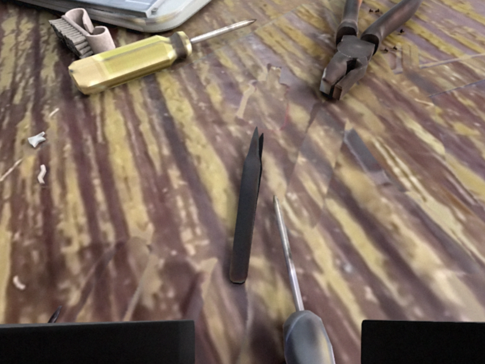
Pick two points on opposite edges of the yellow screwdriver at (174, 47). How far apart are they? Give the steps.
True span: about 15.8 cm
Edges: (73, 81), (251, 23)
Apparent span = sqrt((251 - 73)^2 + (81 - 23)^2) = 187 px
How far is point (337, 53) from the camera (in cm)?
22.0
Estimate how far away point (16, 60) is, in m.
0.245
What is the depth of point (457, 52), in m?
0.241
